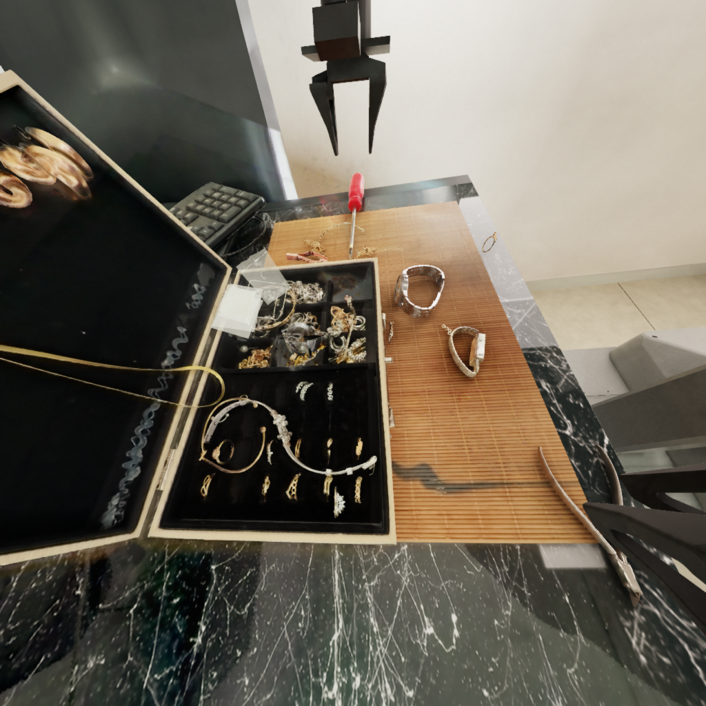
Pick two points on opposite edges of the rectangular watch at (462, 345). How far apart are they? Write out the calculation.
Actual size ≈ 4.9 cm
Endpoints: (460, 370), (464, 326)
Size in the image = √((464 − 460)² + (370 − 326)²) = 44 px
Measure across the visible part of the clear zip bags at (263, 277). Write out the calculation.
Actual size ≈ 3.7 cm
Endpoints: (252, 285), (277, 267)
Size in the image = √((277 − 252)² + (285 − 267)²) = 31 px
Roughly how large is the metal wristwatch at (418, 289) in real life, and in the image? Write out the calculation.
Actual size ≈ 5.6 cm
Endpoints: (396, 282), (439, 297)
Size in the image = √((439 − 396)² + (297 − 282)²) = 46 px
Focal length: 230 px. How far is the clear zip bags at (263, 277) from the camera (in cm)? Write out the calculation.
Distance = focal length × actual size ÷ size in the image = 230 × 3.7 ÷ 31 = 27.5 cm
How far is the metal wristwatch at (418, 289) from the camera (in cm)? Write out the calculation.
Distance = focal length × actual size ÷ size in the image = 230 × 5.6 ÷ 46 = 28.0 cm
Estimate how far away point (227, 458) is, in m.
0.20
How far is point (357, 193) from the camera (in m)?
0.39
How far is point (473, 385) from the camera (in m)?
0.23
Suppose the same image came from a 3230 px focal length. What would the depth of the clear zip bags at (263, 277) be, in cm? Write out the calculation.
Distance = focal length × actual size ÷ size in the image = 3230 × 3.7 ÷ 31 = 385.5 cm
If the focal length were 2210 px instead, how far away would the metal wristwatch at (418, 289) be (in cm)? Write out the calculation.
Distance = focal length × actual size ÷ size in the image = 2210 × 5.6 ÷ 46 = 269.0 cm
